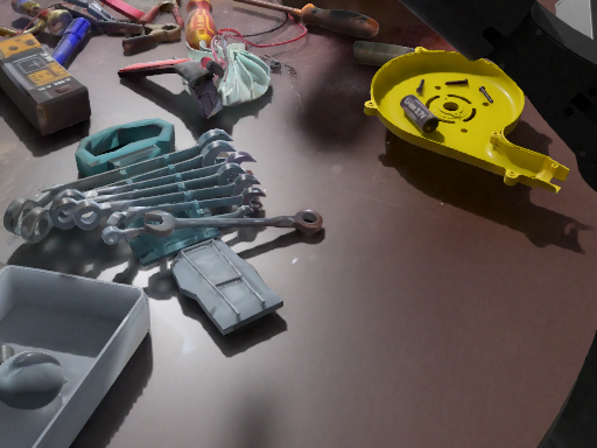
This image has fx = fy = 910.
Q: How long would a straight line from the loose wrench at x=306, y=228 to the yellow fan housing at x=532, y=168 be? Answer in cm. Number only.
A: 22.1
Q: From the camera, how far is the loose wrench at x=306, y=228? Answer in cm. Number only.
A: 80.1
Q: what is distance between the surface at x=348, y=313 and the grey plastic plate at x=215, y=286
Answer in cm. Number only.
A: 11.0
Q: Quick one: depth of the yellow fan housing at x=532, y=168? Answer in cm. Number only.
A: 84.1
Q: Tell me the distance from the viewpoint to the grey plastic plate at x=215, y=286. Answer in cm. Number only.
A: 73.2
